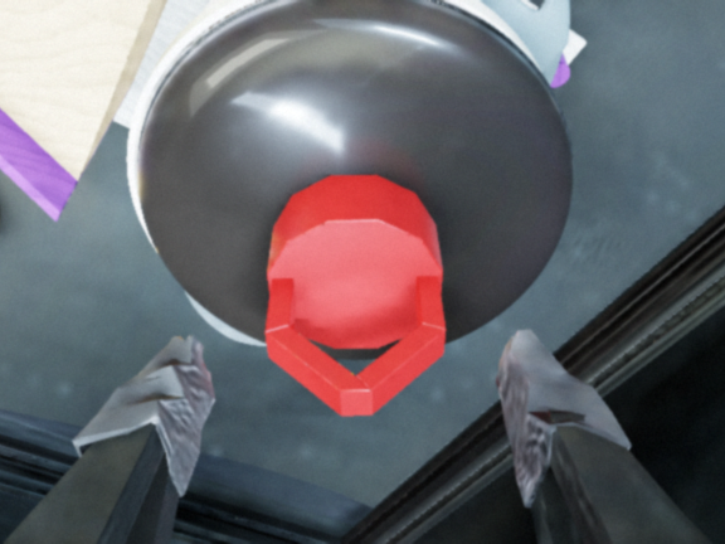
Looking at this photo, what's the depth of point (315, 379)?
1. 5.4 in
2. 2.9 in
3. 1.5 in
1

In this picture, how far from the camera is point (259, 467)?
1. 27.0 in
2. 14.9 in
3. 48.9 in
2

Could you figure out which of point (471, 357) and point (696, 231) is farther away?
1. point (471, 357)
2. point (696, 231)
1

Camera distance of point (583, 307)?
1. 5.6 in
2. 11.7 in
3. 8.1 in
2

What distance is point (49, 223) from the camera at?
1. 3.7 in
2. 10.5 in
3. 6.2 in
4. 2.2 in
2

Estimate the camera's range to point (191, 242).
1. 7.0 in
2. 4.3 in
1

